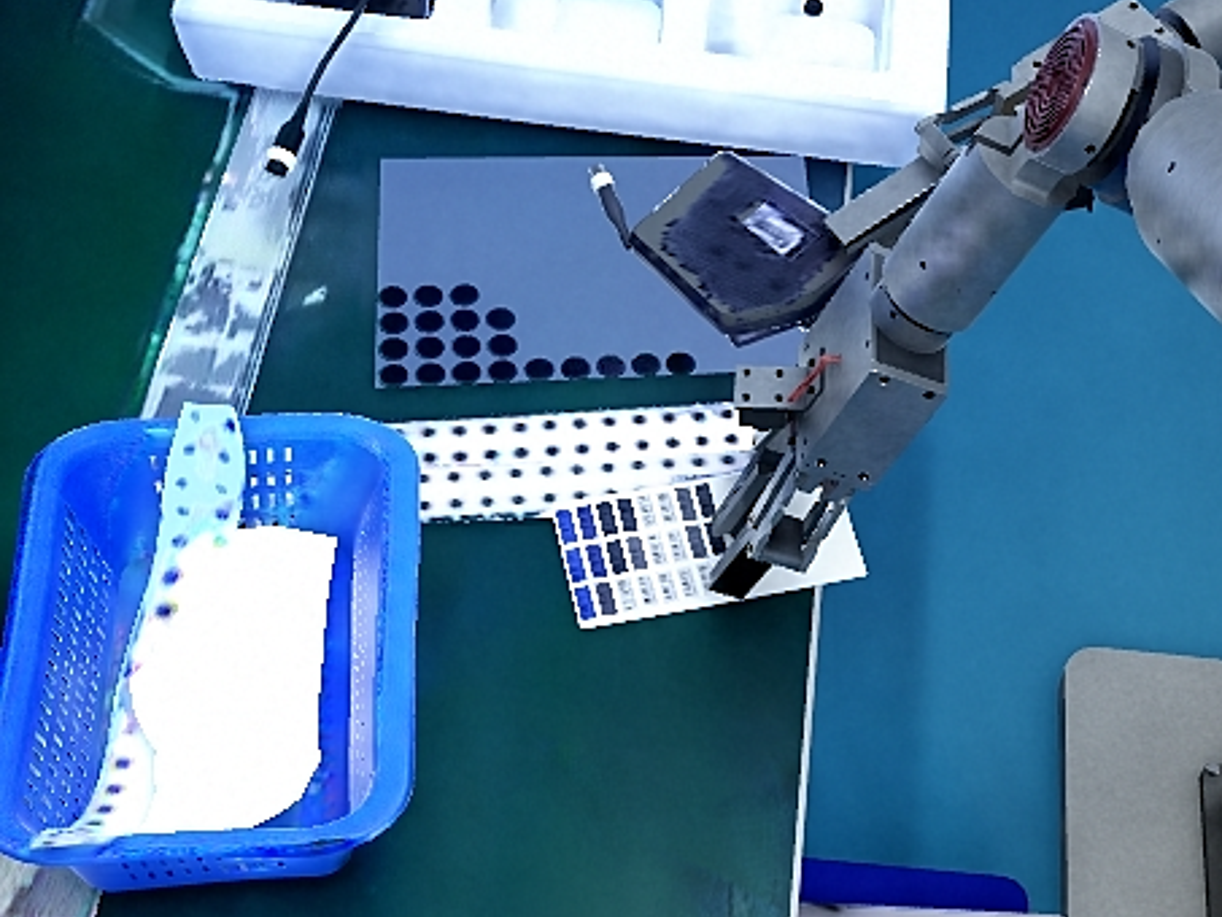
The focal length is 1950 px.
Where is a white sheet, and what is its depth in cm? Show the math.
Position in the image: (252, 667)
Opposite edges: (135, 674), (318, 687)
Apparent size = √((318 − 135)² + (687 − 674)²) = 183 px
True size ≈ 9.0 cm
Distance = focal length × true size ÷ apparent size = 1950 × 9.0 ÷ 183 = 95.9 cm
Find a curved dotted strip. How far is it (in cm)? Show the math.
Position in the image: (190, 524)
Opposite edges: (85, 843), (234, 414)
Apparent size = √((234 − 85)² + (843 − 414)²) = 454 px
True size ≈ 22.6 cm
Distance = focal length × true size ÷ apparent size = 1950 × 22.6 ÷ 454 = 97.1 cm
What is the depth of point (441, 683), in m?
1.02
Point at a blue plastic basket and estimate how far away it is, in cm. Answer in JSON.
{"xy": [120, 503], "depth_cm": 100.8}
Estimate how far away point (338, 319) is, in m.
1.15
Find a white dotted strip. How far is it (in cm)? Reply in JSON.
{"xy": [513, 478], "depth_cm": 109.6}
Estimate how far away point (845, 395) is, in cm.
90.5
